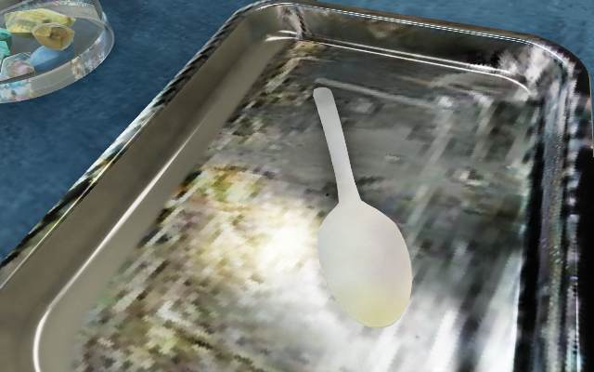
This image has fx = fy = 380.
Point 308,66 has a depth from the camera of 22.7 centimetres.
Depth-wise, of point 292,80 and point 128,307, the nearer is point 128,307.
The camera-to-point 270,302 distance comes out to 13.9 centimetres.
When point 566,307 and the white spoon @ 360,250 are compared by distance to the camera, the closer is point 566,307.
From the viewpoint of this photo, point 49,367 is 13.0 centimetres away.
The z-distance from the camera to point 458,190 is 16.6 centimetres.
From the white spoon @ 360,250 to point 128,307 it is 8.9 centimetres.
